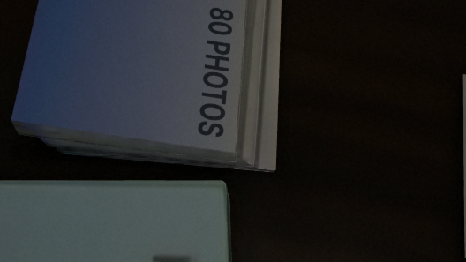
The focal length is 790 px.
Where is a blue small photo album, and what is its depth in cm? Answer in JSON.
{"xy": [142, 41], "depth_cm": 44.7}
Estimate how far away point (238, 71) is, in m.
0.448
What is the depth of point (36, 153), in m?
0.447
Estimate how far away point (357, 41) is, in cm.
48.4
